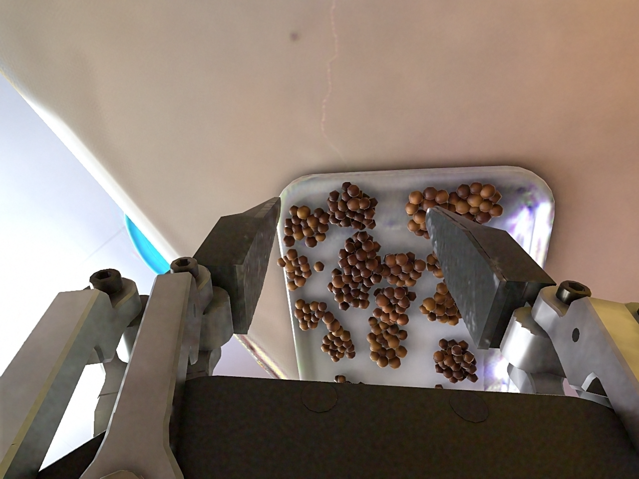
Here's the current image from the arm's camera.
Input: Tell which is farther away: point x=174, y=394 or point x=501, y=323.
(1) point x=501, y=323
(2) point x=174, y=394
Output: 1
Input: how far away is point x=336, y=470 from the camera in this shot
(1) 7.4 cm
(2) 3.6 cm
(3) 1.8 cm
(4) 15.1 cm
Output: 2
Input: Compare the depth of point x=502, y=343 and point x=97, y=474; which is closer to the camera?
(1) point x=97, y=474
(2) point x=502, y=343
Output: 1
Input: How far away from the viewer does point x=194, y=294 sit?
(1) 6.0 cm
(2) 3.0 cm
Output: 1
